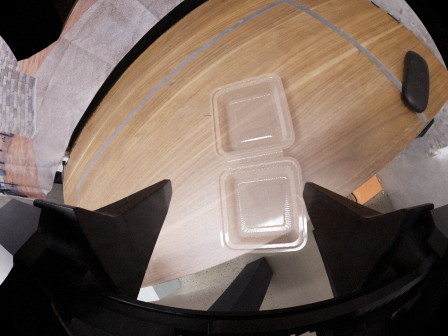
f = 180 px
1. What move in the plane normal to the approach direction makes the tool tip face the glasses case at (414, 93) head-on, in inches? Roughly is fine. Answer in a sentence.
The offset is 13 inches to the right and 4 inches up.
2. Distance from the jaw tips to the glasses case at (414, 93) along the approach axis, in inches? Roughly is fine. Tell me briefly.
5 inches.
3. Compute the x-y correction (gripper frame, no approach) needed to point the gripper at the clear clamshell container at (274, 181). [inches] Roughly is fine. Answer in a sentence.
In gripper coordinates, pointing the fingers straight at the clear clamshell container at (274, 181) calls for a shift of 3 inches to the right and 3 inches down.
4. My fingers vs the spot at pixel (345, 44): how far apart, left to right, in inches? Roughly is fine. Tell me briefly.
About 10 inches to the right.
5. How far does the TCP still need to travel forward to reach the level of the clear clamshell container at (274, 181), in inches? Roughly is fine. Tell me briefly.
7 inches forward.
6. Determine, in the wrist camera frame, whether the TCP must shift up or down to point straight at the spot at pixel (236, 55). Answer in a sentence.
It's up.
